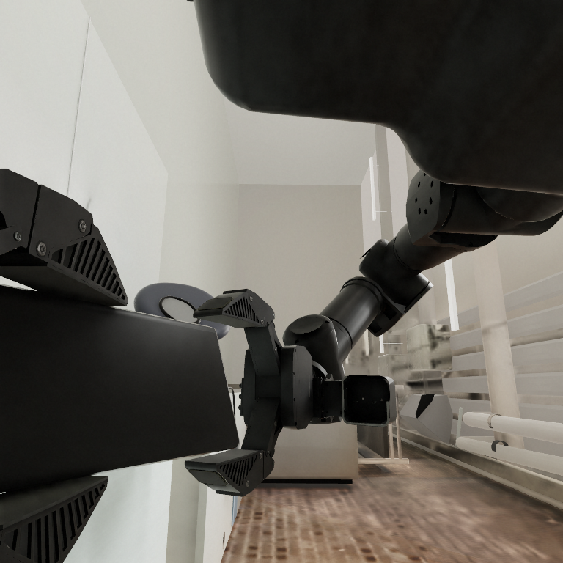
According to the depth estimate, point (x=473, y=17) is 7.4 inches from the camera.
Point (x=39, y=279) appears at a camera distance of 5.9 inches.
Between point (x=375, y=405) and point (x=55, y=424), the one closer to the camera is point (x=55, y=424).
